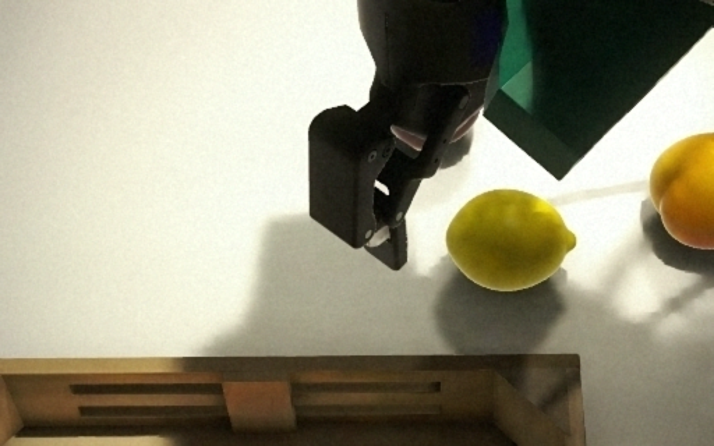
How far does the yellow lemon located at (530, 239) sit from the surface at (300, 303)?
Approximately 4.9 inches
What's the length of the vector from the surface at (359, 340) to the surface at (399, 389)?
Approximately 2.5 inches
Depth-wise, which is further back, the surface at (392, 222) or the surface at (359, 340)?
The surface at (359, 340)
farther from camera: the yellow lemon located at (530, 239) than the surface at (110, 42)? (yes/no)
No
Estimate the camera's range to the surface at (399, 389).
Approximately 27.2 inches
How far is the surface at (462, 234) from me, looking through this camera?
Approximately 28.9 inches
